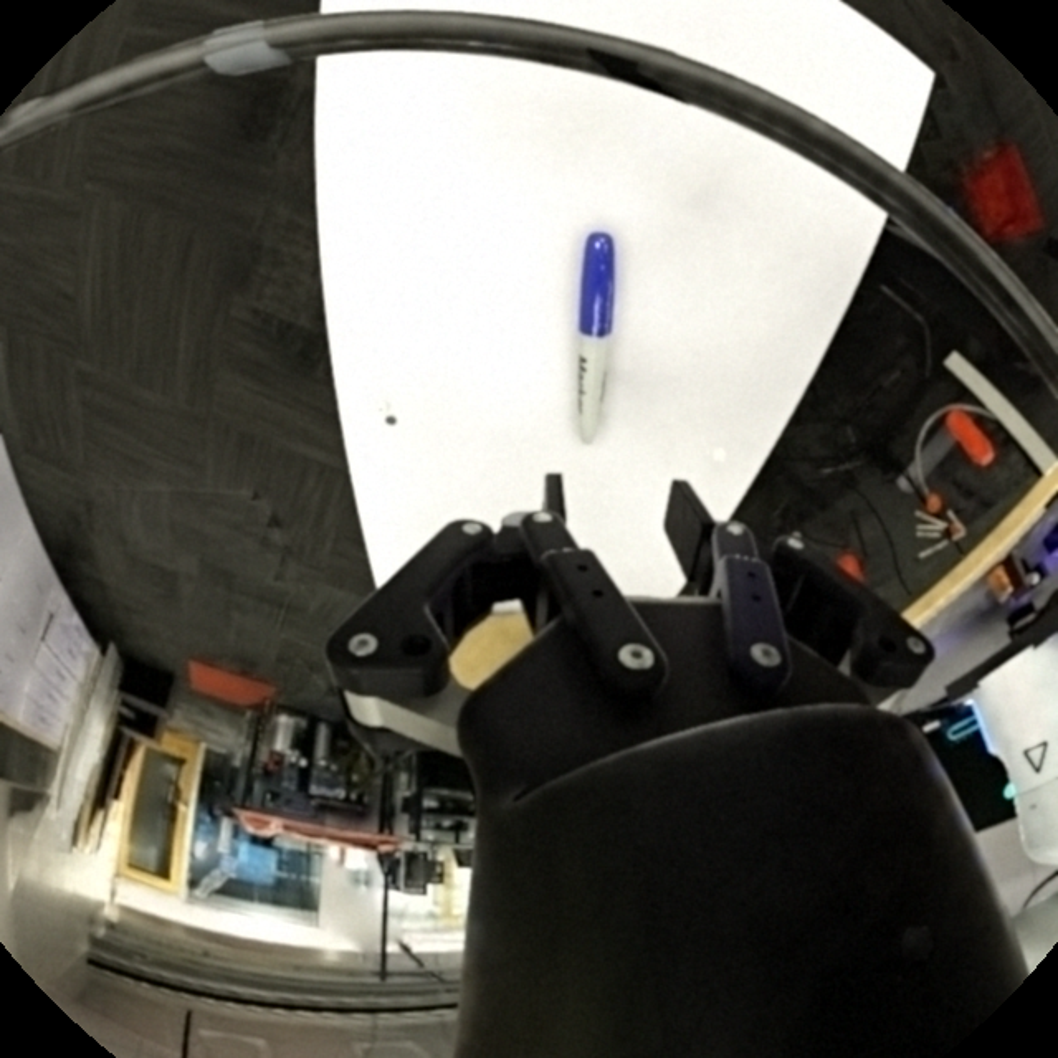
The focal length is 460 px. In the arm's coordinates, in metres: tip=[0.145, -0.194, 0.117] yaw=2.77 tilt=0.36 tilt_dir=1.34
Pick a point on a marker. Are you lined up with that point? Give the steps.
Marker: pixel (590, 367)
Going straight down, the gripper lands at: (586, 363)
Error right in the picture ≈ 0.003 m
Error up in the picture ≈ -0.002 m
Picture right, in the arm's axes = (cos(yaw), sin(yaw)) = (cos(2.77), sin(2.77)) = (-0.932, 0.363)
Picture up, in the arm's axes = (-sin(yaw), cos(yaw)) = (-0.363, -0.932)
Move = error right × picture right + error up × picture up = 0.003 × (-0.932, 0.363) + (-0.002) × (-0.363, -0.932) = (-0.002, 0.003) m
Goal = tip + move = (0.145, -0.194) + (-0.002, 0.003) = (0.143, -0.191) m
Length of the move = √((-0.002)² + 0.003²) = 0.004 m
Lined up (within 0.02 m)? 0.004 < 0.02, so yes
